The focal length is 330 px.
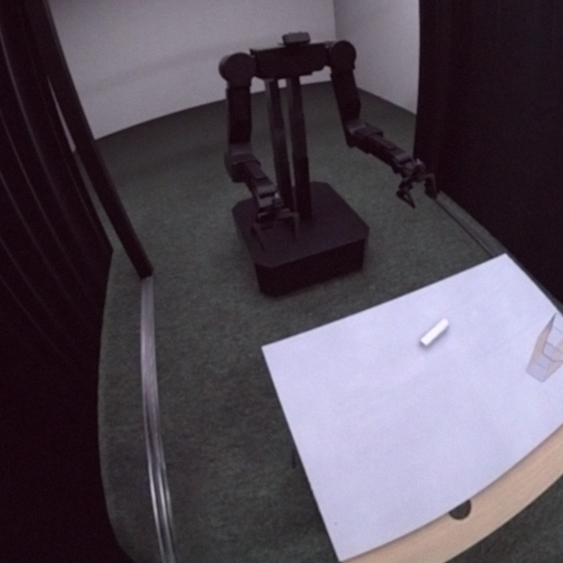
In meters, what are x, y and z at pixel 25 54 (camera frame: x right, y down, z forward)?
(-1.159, -1.040, 0.897)

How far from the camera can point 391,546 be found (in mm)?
432

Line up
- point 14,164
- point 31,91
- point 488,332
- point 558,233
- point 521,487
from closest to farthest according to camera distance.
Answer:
point 521,487
point 488,332
point 14,164
point 31,91
point 558,233

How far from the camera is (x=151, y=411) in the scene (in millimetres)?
1238

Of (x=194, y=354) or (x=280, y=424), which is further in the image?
(x=194, y=354)

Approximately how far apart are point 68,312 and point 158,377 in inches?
19.97

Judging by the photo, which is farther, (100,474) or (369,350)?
(100,474)

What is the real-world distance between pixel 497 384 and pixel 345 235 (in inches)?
42.13

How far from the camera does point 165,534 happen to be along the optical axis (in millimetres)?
882

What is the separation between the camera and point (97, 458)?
3.469 feet

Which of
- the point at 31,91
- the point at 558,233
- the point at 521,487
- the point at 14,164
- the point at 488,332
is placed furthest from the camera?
the point at 558,233

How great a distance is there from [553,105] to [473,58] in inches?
21.84

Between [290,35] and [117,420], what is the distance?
1.671 meters

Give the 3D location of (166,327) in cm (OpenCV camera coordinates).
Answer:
(-58.2, 23.7, 157.9)

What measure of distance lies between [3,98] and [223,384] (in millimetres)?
1524

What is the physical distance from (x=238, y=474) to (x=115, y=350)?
89.8cm

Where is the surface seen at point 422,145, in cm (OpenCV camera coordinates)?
(104.7, -98.9, 210.4)

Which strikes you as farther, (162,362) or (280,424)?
(162,362)

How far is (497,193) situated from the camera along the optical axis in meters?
1.592

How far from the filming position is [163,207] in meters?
2.369

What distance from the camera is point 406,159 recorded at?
104.5 centimetres

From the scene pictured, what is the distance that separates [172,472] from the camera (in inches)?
42.54

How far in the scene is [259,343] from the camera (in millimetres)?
1471
